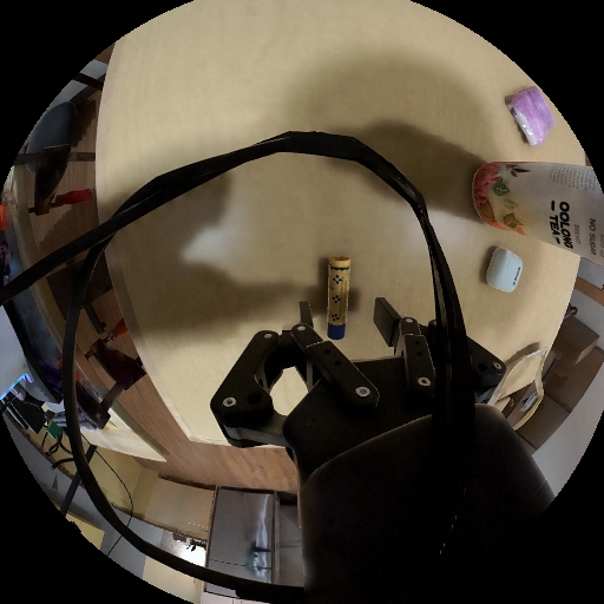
the spot at 398,73 depth (from camera) - 3.9 inches
lens-to-white earbud case located at 503,262 distance - 6.0 inches
spatial distance the white earbud case located at 503,262 to the bag located at 542,352 - 11.1 inches
the bag located at 542,352 z distance from camera - 8.8 inches
